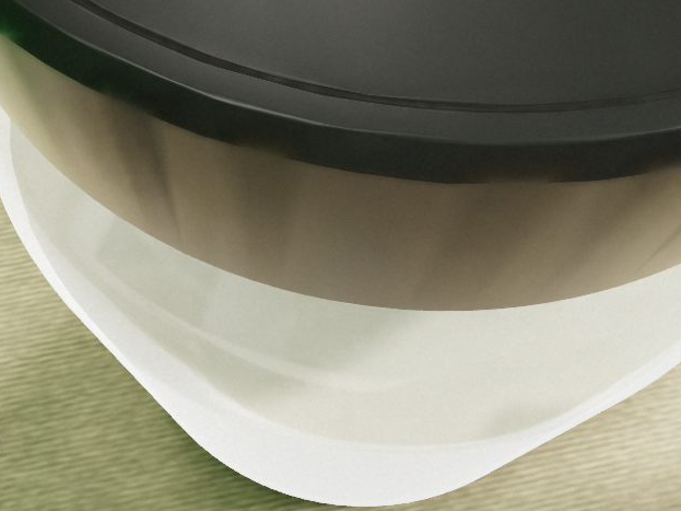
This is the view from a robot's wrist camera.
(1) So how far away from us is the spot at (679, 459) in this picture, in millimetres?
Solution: 204 millimetres
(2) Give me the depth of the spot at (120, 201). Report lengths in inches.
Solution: 2.7 inches
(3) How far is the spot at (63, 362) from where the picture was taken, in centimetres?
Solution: 20.8 centimetres
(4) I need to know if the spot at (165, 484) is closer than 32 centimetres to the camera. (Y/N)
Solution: Y
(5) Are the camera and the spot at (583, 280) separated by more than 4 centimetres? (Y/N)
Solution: Y
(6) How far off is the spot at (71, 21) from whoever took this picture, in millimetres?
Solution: 49 millimetres
